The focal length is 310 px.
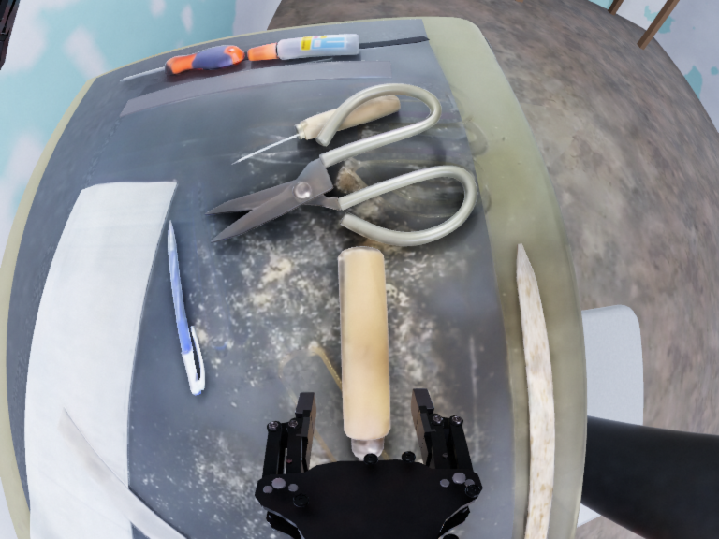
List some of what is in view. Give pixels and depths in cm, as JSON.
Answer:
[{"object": "beige wooden strip", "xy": [540, 356], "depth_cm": 19.3}, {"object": "blue ballpoint pen", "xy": [183, 318], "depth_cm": 20.9}, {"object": "scissors", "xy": [301, 194], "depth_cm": 21.9}, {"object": "long grey strip", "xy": [127, 499], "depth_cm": 16.4}, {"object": "white fabric sheet", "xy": [68, 328], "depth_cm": 20.0}, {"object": "wood handled chisel", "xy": [366, 343], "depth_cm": 18.5}]

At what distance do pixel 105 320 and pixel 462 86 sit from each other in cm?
40.9

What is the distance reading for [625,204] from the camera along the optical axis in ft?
2.704

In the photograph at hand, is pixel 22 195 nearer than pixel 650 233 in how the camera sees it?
Yes

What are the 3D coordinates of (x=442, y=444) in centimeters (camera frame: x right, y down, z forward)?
(3.8, 8.1, 12.4)

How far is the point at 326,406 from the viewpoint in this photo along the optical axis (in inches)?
8.09

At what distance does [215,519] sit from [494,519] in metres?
0.216

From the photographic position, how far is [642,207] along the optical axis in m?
0.820

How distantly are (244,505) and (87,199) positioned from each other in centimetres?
32.9

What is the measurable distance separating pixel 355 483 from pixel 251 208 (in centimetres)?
20.1

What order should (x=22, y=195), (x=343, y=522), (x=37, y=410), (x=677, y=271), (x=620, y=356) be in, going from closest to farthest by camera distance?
(x=343, y=522)
(x=37, y=410)
(x=22, y=195)
(x=620, y=356)
(x=677, y=271)

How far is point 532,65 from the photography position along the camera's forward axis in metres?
1.010

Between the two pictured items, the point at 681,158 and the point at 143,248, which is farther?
the point at 681,158

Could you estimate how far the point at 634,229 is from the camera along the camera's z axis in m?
0.797

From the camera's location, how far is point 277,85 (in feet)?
0.911

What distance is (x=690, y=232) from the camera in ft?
2.581

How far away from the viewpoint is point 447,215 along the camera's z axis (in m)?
0.235

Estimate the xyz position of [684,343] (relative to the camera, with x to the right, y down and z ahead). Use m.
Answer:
(1.198, 0.274, 0.671)
